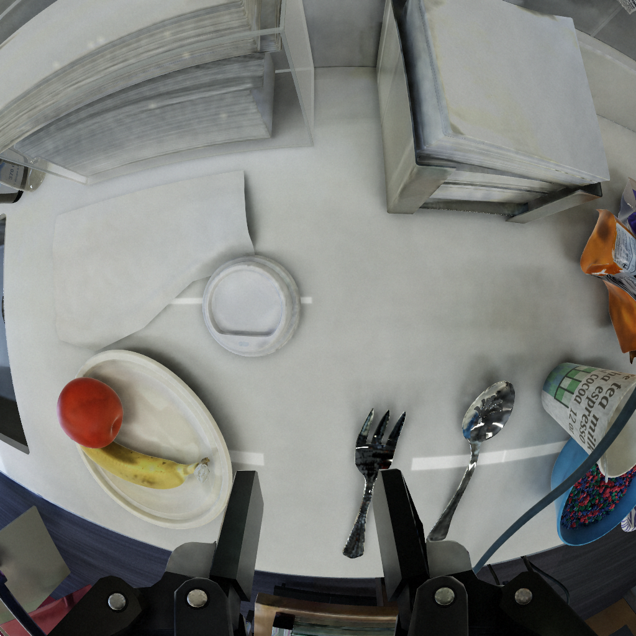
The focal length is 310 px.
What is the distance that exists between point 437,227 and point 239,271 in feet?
0.580

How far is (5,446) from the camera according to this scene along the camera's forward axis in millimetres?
351

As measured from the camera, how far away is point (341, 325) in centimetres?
27.3

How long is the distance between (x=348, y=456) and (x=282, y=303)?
6.34 inches

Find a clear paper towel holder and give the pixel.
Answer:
(272, 92)

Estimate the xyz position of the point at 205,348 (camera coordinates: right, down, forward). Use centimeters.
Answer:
(-10.7, 2.9, 28.7)

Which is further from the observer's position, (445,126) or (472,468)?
(472,468)

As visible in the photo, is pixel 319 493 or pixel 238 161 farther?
pixel 319 493

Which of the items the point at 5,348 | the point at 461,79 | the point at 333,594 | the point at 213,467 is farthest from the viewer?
the point at 333,594

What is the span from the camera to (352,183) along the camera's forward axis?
260 millimetres

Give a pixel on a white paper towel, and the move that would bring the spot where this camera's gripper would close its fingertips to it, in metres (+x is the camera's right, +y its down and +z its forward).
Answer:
(185,223), offset (-0.128, -0.145, 0.183)

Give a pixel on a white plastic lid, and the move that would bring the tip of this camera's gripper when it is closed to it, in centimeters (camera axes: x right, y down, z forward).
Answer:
(235, 318), offset (-7.2, -5.4, 17.5)

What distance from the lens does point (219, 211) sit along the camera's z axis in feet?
0.872

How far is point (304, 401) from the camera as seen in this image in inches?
11.15

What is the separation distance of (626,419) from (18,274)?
66.1 centimetres

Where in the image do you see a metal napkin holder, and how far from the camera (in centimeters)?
(402, 171), 18.4 centimeters

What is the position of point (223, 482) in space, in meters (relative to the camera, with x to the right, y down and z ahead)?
(-0.094, 0.165, 0.276)

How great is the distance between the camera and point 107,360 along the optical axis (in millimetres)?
277

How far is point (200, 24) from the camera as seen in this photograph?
0.100 m

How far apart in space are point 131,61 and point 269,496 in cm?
38.8

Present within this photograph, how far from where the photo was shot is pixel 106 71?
4.49 inches
